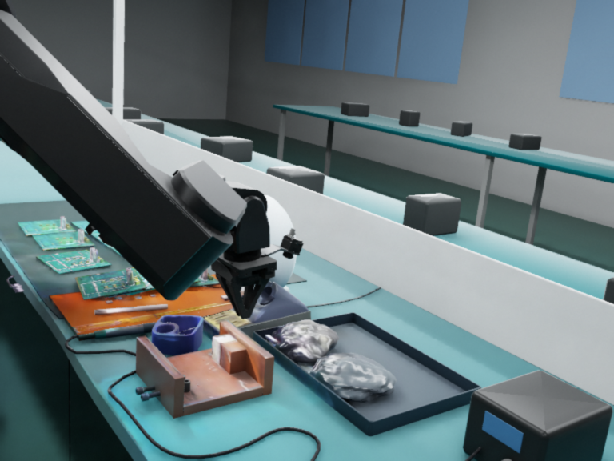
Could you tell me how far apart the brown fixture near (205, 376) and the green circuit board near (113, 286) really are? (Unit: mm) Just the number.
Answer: 409
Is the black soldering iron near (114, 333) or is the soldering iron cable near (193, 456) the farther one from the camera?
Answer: black soldering iron
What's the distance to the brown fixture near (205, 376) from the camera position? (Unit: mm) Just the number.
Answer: 1013
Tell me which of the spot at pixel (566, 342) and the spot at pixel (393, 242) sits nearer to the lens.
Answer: spot at pixel (566, 342)
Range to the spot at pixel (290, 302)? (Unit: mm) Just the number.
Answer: 1236
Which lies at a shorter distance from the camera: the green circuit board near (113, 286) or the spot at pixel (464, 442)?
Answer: spot at pixel (464, 442)
